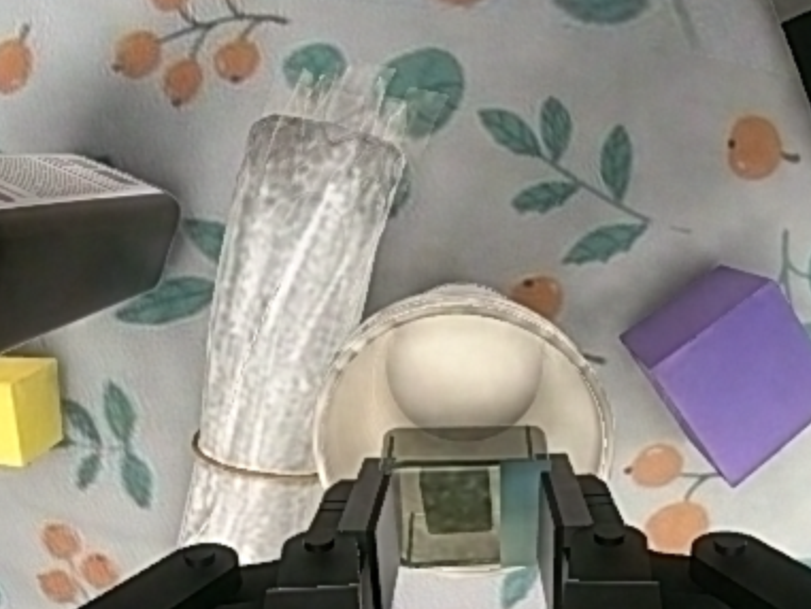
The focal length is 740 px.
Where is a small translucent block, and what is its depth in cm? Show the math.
Position in the image: (452, 503)
Endpoints: (394, 498), (538, 495)
Apparent span = √((538 - 394)² + (498 - 495)²) = 144 px
Actual span ≈ 2.9 cm
Distance = focal length · actual span / apparent span = 740 · 2.9 / 144 = 14.9 cm
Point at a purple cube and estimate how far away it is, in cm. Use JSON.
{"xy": [726, 367], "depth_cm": 22.3}
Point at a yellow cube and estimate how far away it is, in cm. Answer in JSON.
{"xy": [7, 416], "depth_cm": 24.1}
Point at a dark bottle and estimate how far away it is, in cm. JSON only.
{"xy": [22, 226], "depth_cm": 15.1}
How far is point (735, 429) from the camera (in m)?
0.23
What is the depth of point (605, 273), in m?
0.27
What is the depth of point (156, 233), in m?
0.24
